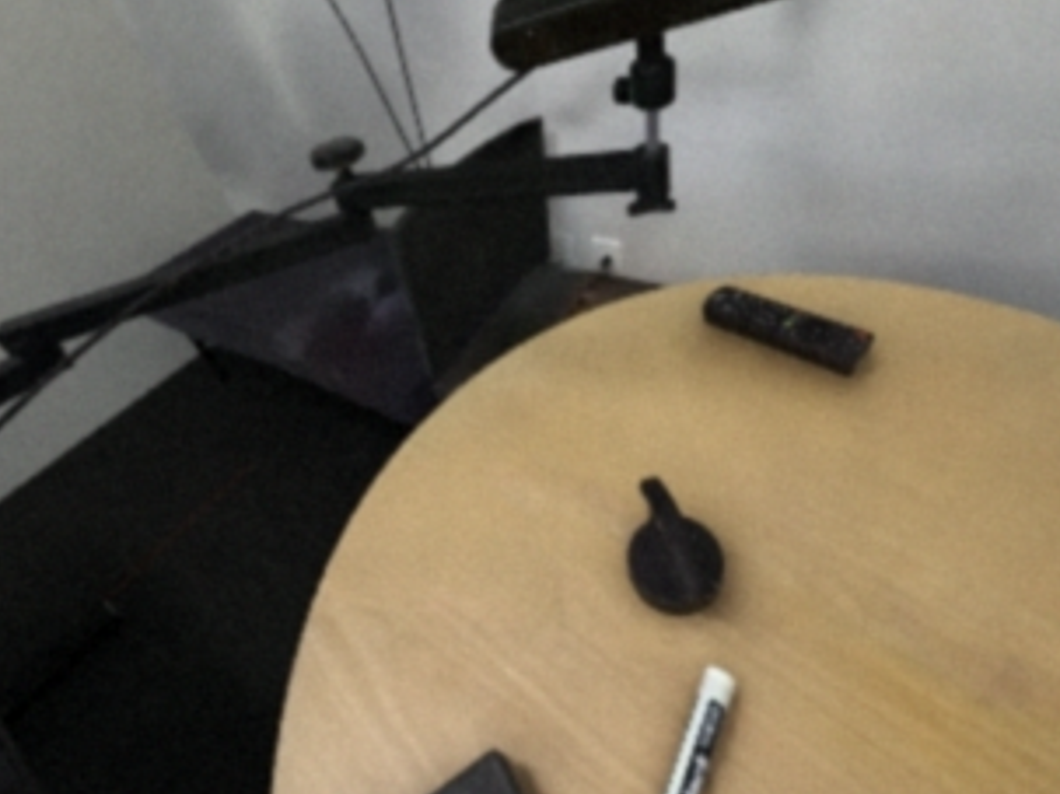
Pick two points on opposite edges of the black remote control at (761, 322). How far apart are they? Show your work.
True size ≈ 15.6 cm
Opposite edges: (703, 303), (863, 357)
Size in pixels = √((863 - 703)² + (357 - 303)²) = 169 px
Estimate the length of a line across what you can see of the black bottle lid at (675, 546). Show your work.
True size ≈ 8.0 cm
Opposite edges: (675, 500), (675, 615)
Size in pixels = 615 - 500 = 115 px
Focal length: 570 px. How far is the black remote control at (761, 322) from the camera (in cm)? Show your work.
Depth = focal length × true size / size in pixels = 570 × 15.6 / 169 = 52.6 cm
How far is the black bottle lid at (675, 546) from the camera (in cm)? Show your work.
Depth = focal length × true size / size in pixels = 570 × 8.0 / 115 = 39.7 cm
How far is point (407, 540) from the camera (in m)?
0.481
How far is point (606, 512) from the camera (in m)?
0.468
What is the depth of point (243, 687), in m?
1.106
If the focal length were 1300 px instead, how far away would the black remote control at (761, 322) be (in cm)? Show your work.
Depth = focal length × true size / size in pixels = 1300 × 15.6 / 169 = 120.0 cm
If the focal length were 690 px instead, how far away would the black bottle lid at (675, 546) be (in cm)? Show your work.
Depth = focal length × true size / size in pixels = 690 × 8.0 / 115 = 48.0 cm
